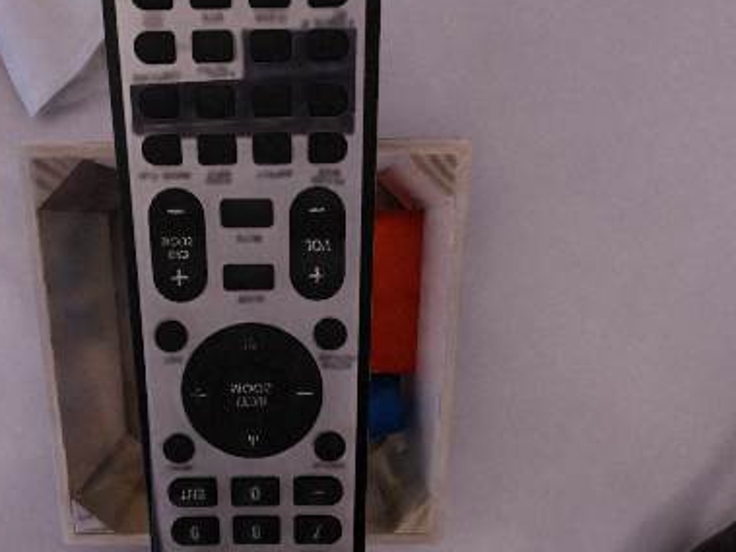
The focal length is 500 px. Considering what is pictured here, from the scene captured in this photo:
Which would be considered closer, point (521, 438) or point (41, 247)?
point (41, 247)

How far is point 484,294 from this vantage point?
22.6 centimetres

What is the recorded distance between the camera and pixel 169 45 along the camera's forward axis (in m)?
0.092

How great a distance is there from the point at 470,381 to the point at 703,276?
105 millimetres

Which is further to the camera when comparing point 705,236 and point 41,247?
point 705,236

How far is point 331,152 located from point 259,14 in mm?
27

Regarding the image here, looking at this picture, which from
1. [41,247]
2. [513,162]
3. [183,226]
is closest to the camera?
[183,226]

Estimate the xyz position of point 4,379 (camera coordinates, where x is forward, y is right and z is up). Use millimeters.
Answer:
(196, -164, -46)

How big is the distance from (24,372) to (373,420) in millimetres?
157

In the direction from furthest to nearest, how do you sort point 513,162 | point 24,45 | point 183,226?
point 513,162, point 24,45, point 183,226

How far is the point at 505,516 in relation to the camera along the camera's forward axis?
0.778 feet

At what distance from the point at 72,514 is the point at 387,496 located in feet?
0.375

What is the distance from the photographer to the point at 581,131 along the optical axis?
22.6 cm

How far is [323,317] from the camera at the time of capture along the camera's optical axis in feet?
0.334

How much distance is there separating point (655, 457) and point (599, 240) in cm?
10.6

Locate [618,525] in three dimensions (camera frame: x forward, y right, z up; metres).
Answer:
(0.246, 0.118, -0.122)

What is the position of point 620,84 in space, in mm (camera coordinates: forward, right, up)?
(227, 94, 71)

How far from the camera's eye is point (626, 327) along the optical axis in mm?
237

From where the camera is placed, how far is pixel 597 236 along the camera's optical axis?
0.757ft

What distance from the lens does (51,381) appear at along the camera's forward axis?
0.462ft

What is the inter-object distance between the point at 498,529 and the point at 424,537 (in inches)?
3.57

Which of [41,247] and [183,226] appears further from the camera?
[41,247]

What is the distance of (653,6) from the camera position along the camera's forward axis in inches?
8.89
